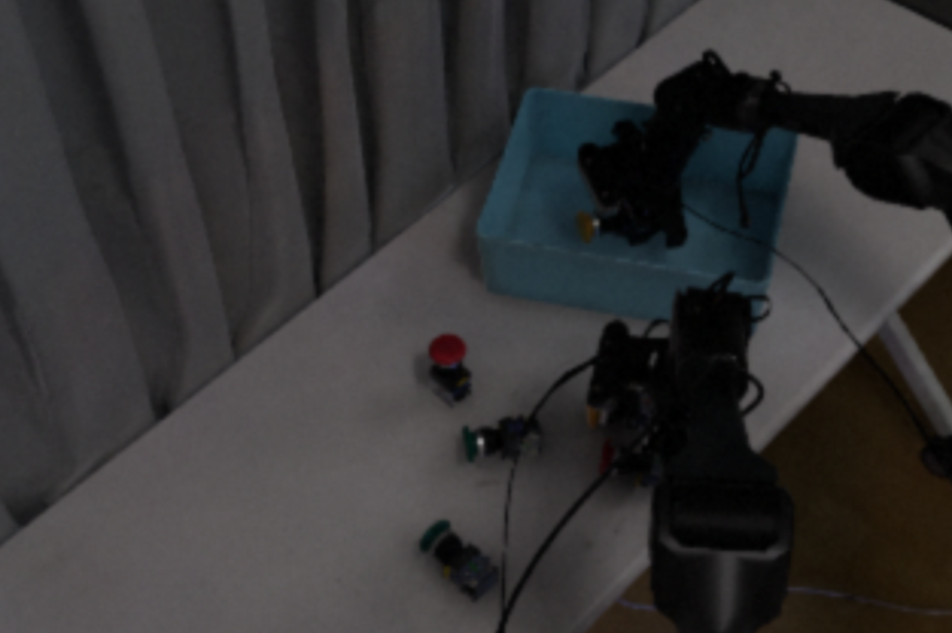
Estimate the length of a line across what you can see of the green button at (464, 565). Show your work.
Actual size ~ 8.2 cm
Endpoints: (425, 532), (489, 587)
Apparent size = sqrt((489 - 425)**2 + (587 - 532)**2) = 84 px
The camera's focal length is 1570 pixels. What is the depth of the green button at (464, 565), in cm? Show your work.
Depth = focal length * actual size / apparent size = 1570 * 8.2 / 84 = 153.3 cm
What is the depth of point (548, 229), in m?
1.794
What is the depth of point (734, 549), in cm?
107.3
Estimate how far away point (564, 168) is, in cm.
185.5
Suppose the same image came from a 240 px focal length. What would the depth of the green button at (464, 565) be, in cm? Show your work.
Depth = focal length * actual size / apparent size = 240 * 8.2 / 84 = 23.4 cm
